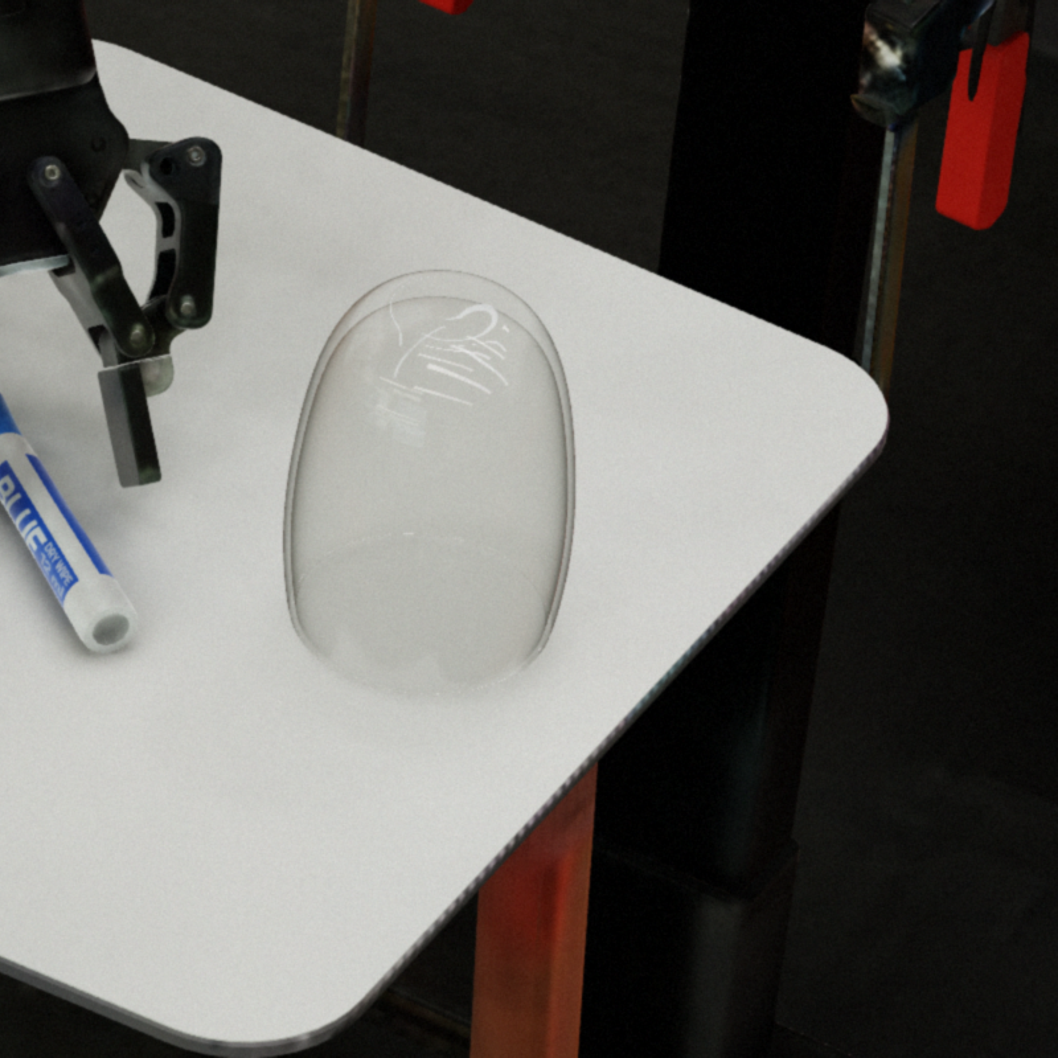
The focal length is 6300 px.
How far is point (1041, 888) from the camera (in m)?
2.834
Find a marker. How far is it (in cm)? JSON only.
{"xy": [52, 521], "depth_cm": 193.1}
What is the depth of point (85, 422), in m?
2.001
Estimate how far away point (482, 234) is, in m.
2.104
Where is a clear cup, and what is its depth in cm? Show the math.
Location: (423, 423)
Edges: (429, 270), (429, 695)
Span in pixels = 695 - 270 = 425 px
True span ≈ 13.0 cm
Depth = focal length × true span / span in pixels = 6300 × 13.0 / 425 = 192.7 cm
